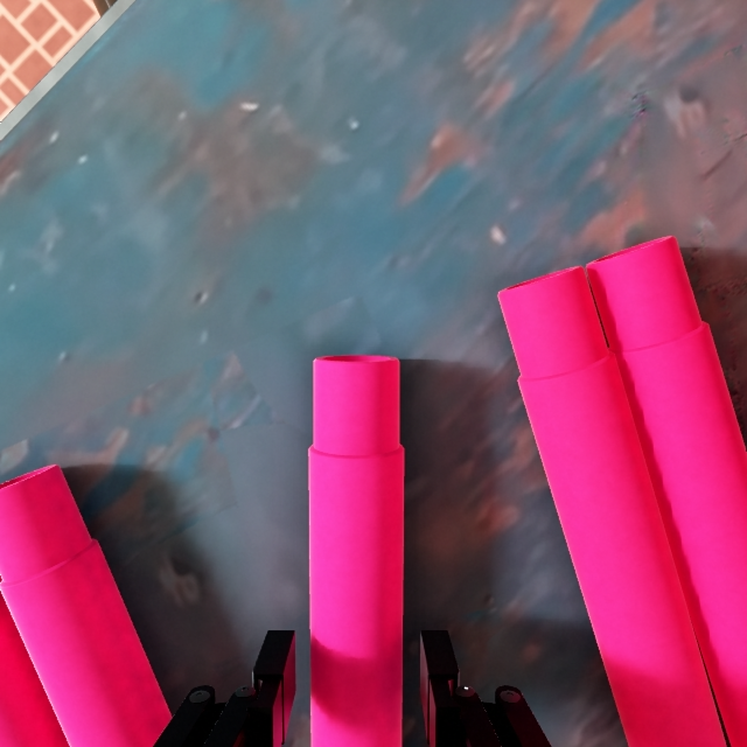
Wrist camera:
move to the spot at pixel (691, 607) in tool frame:
3.6 in right / 0.5 in up / 0.3 in forward
lateral and vertical gripper move to the spot at pixel (674, 542):
3.4 in right / 1.3 in up
the spot at pixel (672, 557) L-R distance from jaws:
3.4 in right
sensor-to-spot at pixel (672, 557) distance:
7.0 in
Own-frame vertical gripper shift toward the spot at pixel (672, 557):
up
the spot at pixel (674, 542) depth (from camera):
6.8 in
